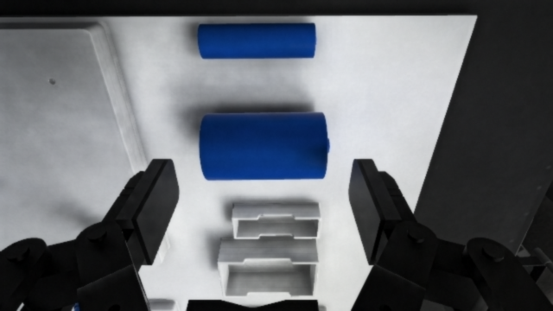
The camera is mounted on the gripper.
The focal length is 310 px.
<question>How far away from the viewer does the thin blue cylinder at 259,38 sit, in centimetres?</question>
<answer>Roughly 13 centimetres</answer>
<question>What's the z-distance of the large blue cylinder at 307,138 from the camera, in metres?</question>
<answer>Roughly 0.14 metres</answer>
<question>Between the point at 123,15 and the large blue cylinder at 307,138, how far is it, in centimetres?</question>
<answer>Roughly 10 centimetres</answer>
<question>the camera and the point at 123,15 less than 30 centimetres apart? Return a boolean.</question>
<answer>True</answer>
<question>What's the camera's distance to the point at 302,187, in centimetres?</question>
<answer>Roughly 19 centimetres</answer>
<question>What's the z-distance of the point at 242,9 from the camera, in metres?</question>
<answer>Roughly 0.14 metres</answer>
